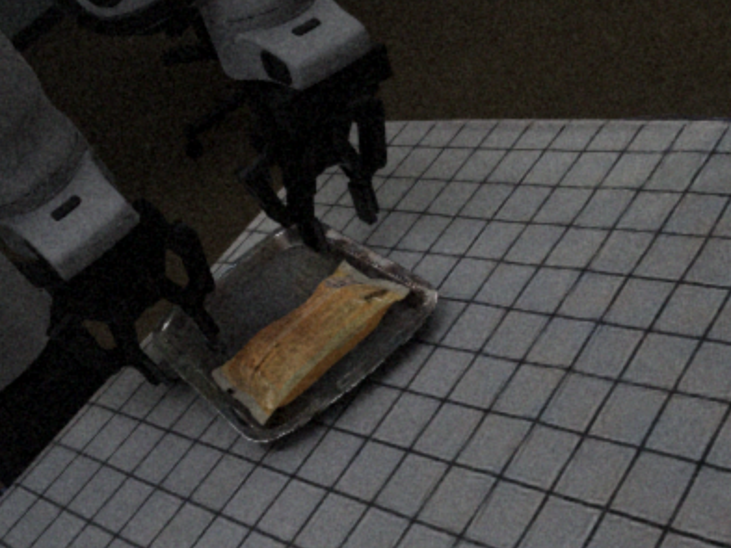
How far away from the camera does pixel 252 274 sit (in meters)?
0.92

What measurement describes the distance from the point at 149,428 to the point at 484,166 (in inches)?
14.83

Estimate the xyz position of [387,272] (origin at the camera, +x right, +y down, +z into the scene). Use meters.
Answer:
(0.018, -0.001, 0.809)

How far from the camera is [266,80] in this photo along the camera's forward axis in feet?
2.35

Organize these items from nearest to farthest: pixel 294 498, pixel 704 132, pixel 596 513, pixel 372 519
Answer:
1. pixel 596 513
2. pixel 372 519
3. pixel 294 498
4. pixel 704 132

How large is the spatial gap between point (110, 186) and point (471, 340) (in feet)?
0.91

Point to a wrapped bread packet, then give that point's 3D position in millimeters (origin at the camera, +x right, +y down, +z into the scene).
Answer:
(283, 361), at (-62, 67, 750)

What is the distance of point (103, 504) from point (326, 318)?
0.23m

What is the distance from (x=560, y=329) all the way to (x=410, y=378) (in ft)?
0.38

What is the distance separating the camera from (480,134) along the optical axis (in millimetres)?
950

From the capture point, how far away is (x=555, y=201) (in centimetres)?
81.6

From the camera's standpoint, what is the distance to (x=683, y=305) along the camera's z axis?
26.11 inches

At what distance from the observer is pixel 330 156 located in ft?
2.65

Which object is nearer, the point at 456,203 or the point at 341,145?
the point at 341,145

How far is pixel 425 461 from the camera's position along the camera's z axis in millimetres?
654

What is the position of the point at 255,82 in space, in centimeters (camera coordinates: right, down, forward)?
(-8.1, -14.1, 74.0)

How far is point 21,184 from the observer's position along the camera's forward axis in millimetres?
640

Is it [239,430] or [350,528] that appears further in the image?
[239,430]
